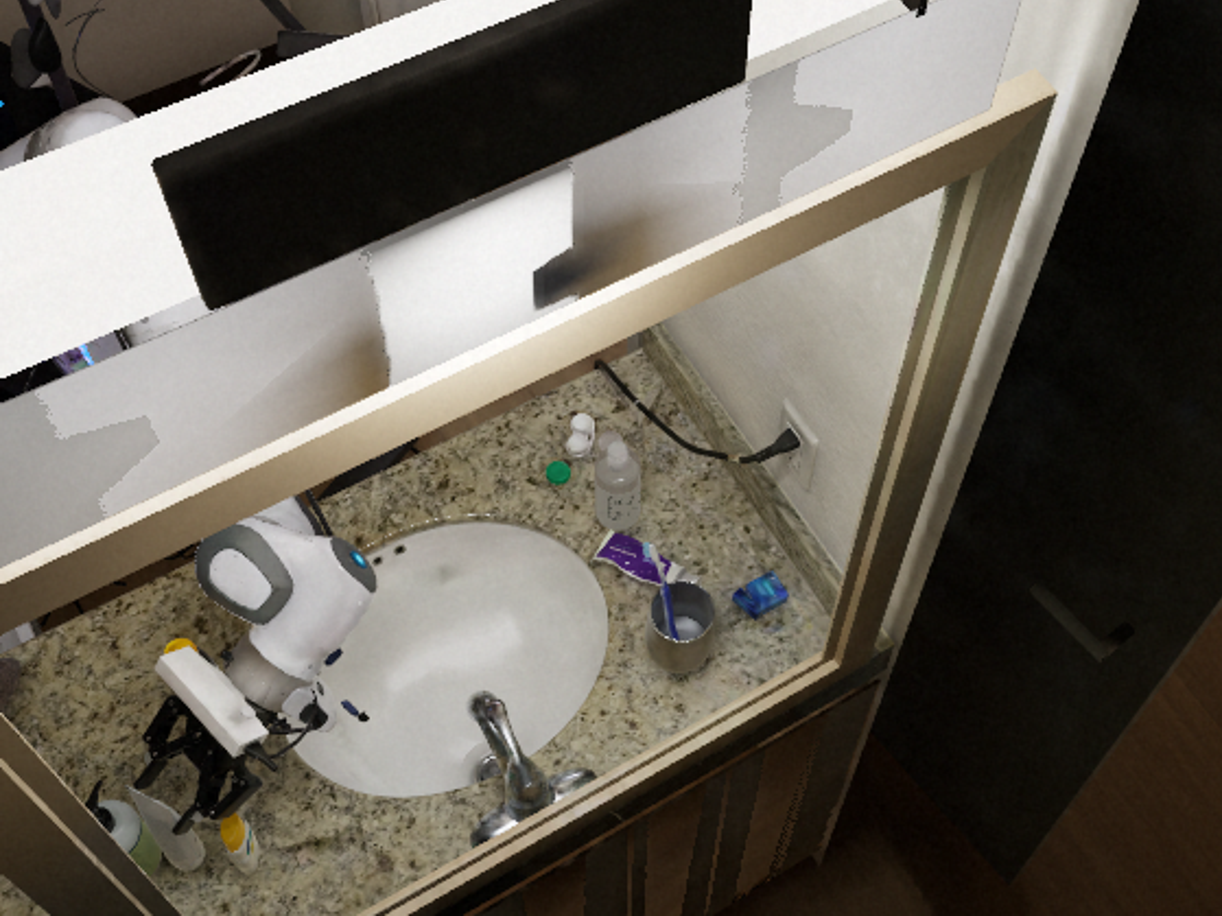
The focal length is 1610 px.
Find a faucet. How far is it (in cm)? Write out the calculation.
Position in the image: (523, 792)
Endpoints: (497, 699), (533, 807)
Size in the image = √((533 − 497)² + (807 − 699)²) = 114 px
Physical size ≈ 12.6 cm
Distance = focal length × physical size / size in the image = 1610 × 12.6 / 114 = 177.9 cm
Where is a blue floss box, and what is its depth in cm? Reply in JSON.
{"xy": [753, 595], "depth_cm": 201.6}
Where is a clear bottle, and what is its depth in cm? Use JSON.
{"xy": [608, 488], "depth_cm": 198.1}
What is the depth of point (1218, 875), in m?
2.707
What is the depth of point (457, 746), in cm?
206.9
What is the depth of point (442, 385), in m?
0.945
